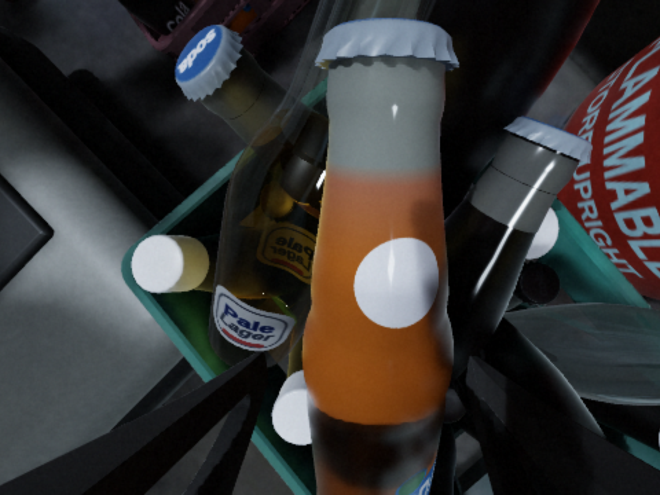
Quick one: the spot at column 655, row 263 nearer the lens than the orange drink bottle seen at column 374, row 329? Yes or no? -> no
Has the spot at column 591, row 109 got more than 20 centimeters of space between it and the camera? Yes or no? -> yes
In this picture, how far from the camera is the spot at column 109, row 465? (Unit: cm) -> About 5.7 centimeters from the camera.
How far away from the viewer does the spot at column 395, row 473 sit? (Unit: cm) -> 8.4 centimeters from the camera.
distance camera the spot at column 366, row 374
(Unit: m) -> Maybe 0.070 meters.
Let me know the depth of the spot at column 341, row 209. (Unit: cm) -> Around 6.2 centimeters.
